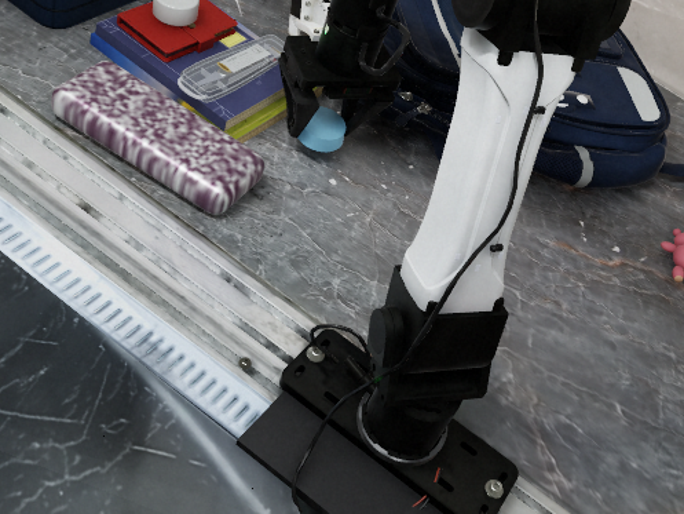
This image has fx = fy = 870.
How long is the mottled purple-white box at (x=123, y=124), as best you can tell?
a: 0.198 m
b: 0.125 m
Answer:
a: 0.198 m
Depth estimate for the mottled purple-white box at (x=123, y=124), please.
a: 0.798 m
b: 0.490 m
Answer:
a: 0.798 m
